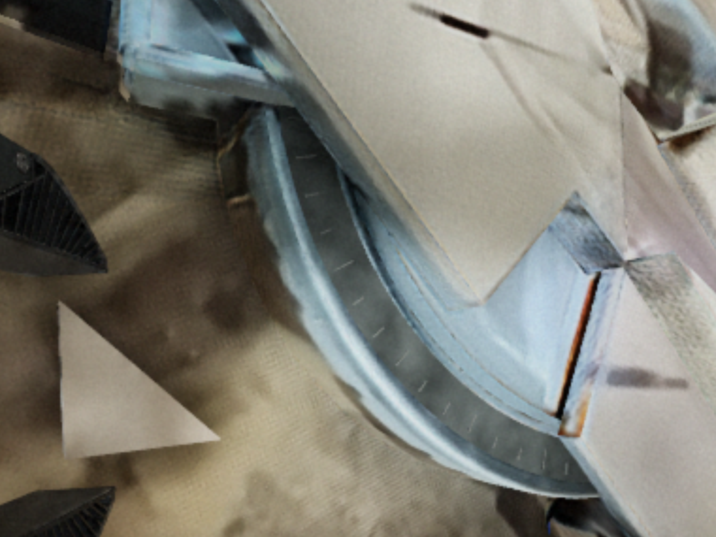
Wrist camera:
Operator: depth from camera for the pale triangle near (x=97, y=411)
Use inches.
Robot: Approximately 6.8 inches.
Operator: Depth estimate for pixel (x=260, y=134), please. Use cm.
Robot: Estimated at 19.9 centimeters.
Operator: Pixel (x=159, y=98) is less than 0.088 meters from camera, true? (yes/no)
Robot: No
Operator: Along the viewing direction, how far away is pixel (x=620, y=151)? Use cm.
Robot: Its depth is about 23.4 centimeters.
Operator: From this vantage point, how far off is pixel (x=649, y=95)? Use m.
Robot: Pixel (x=649, y=95) sits about 0.284 meters away.
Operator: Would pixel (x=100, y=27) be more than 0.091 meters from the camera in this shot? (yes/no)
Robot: Yes
